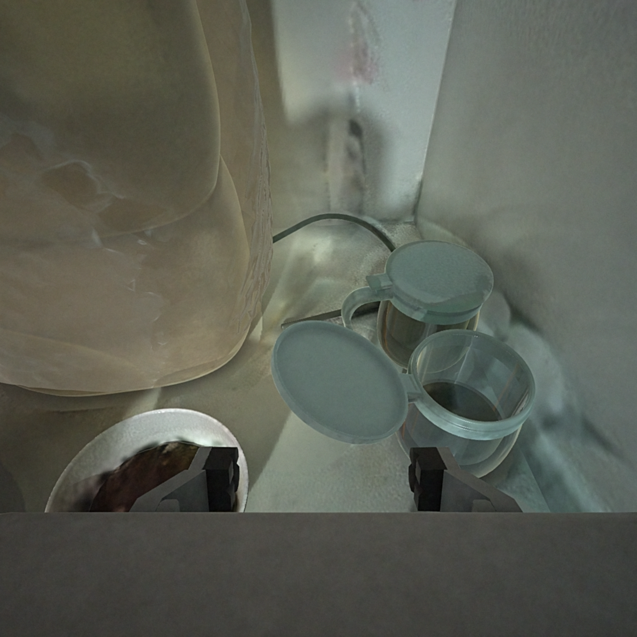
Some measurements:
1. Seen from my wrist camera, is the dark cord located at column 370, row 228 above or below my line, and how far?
Shift 0.072 m up to line up.
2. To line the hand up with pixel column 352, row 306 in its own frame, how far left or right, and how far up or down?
To center pixel column 352, row 306 on the tool axis, the gripper moves 0.025 m right and 0.021 m up.
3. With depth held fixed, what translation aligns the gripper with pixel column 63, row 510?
0.154 m left and 0.076 m down to line up with pixel column 63, row 510.
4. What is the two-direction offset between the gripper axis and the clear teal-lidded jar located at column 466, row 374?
The alignment correction needed for the clear teal-lidded jar located at column 466, row 374 in the gripper's own frame is 0.114 m right and 0.029 m down.
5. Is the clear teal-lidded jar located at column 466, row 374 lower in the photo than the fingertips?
No.
